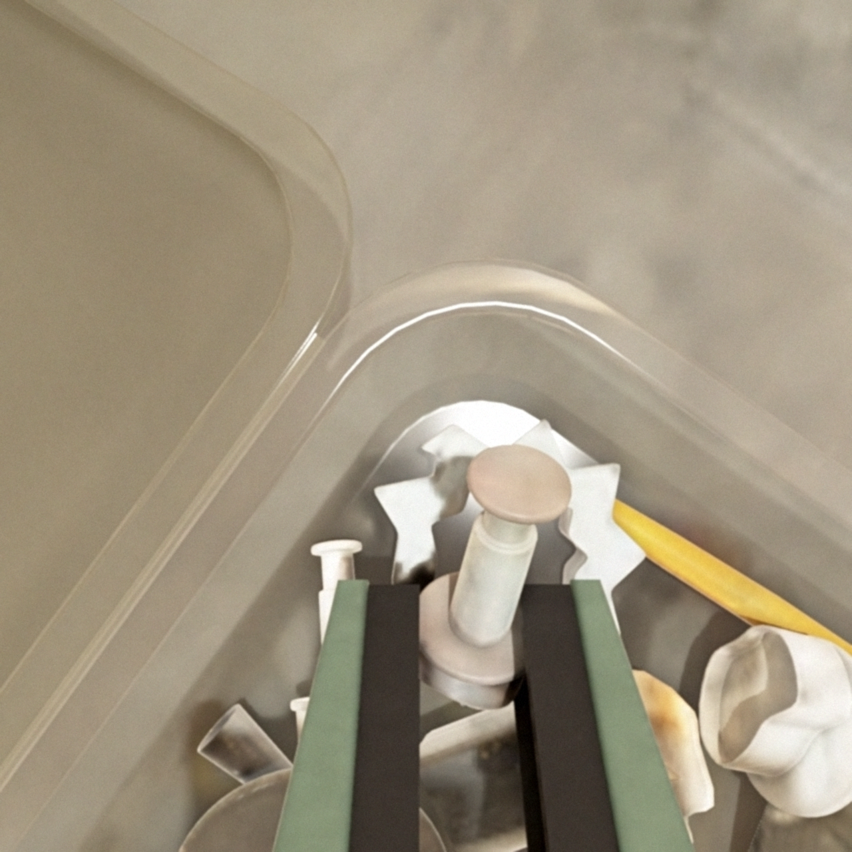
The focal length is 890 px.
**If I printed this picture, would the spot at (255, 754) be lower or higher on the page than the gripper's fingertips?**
lower

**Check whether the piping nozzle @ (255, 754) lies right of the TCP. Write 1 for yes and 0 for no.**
0

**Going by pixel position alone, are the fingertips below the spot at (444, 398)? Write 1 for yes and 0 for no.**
1

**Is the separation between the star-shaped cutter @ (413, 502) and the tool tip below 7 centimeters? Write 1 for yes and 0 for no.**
1

